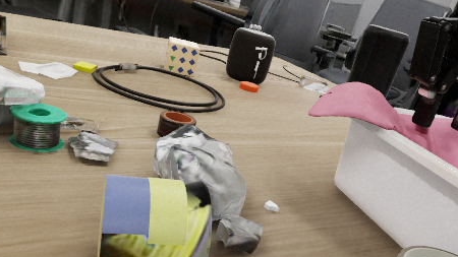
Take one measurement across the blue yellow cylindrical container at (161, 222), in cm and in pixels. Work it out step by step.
Real size ≈ 6.3 cm
Edges: (99, 225), (211, 233)
Apparent size = √((211 - 99)² + (233 - 225)²) = 112 px
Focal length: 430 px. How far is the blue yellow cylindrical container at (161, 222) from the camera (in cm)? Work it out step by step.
Depth = focal length × real size / apparent size = 430 × 6.3 / 112 = 24.2 cm
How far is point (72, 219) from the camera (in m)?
0.318
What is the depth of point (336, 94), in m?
0.457
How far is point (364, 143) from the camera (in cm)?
44.4
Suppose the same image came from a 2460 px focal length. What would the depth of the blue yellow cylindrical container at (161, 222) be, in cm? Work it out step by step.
Depth = focal length × real size / apparent size = 2460 × 6.3 / 112 = 138.4 cm
